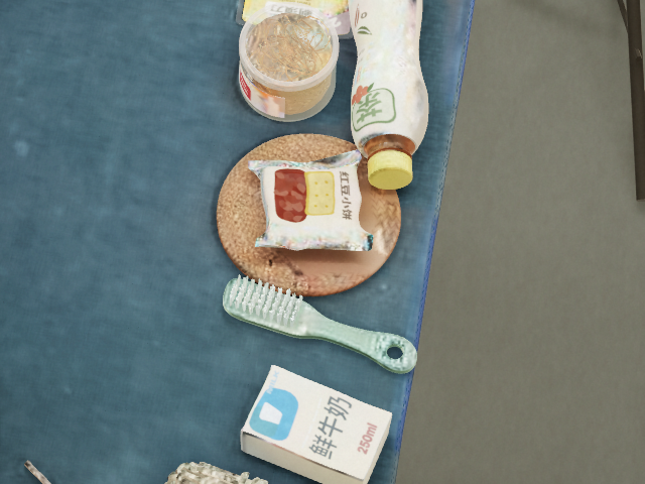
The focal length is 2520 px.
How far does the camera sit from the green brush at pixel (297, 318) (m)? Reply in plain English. That's 2.11 m.
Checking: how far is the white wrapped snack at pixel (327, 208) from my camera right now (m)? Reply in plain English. That's 2.13 m.
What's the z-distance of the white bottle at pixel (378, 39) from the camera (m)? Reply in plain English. Close to 2.19 m.
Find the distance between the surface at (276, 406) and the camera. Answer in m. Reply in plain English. Depth: 2.04 m.
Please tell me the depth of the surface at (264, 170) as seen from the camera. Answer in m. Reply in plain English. 2.15 m from the camera.
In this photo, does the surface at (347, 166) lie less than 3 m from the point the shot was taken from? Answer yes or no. yes
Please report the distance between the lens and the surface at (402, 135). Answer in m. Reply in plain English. The camera is 2.15 m from the surface at (402, 135).
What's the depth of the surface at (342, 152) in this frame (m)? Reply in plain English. Roughly 2.19 m from the viewpoint.
